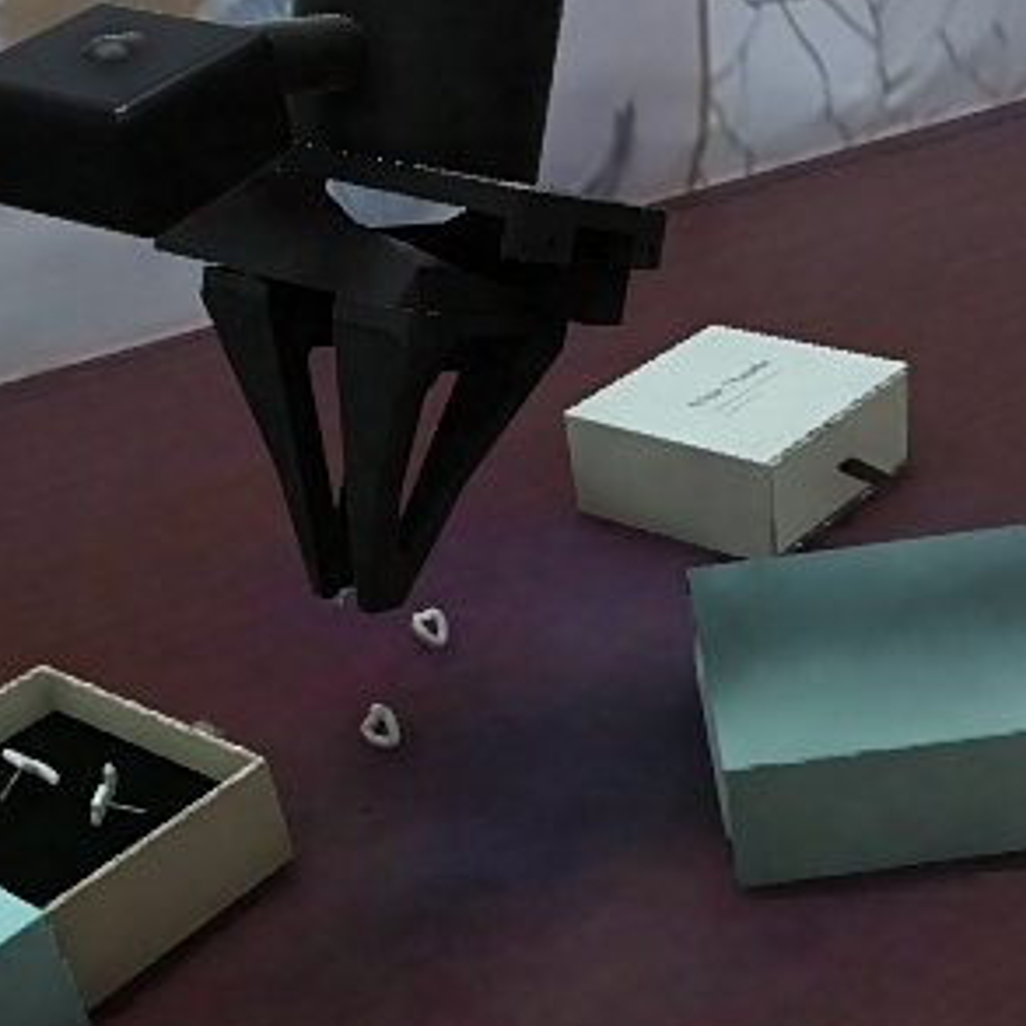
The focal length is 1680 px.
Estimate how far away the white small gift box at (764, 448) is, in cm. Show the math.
Actual span ≈ 10.6 cm
Edges: (569, 409), (896, 475)
Apparent span = √((896 - 569)² + (475 - 409)²) = 334 px
Distance = focal length · actual span / apparent span = 1680 · 10.6 / 334 = 53.3 cm
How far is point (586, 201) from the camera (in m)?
0.345
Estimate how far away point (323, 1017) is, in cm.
37.3
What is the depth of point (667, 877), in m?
0.401
